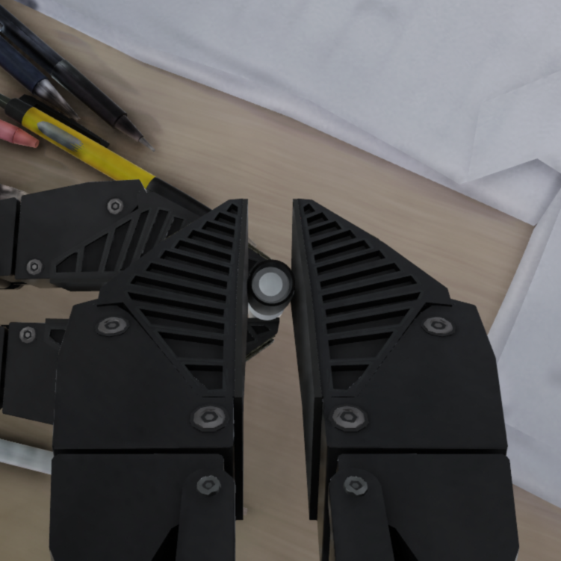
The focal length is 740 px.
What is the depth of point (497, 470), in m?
0.094
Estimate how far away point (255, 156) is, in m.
0.361
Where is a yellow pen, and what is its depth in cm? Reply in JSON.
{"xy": [85, 148], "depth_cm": 35.0}
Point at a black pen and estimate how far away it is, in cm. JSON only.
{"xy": [87, 94], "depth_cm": 35.8}
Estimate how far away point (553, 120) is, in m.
0.358
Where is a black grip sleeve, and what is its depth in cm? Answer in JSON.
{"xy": [261, 305], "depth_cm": 15.4}
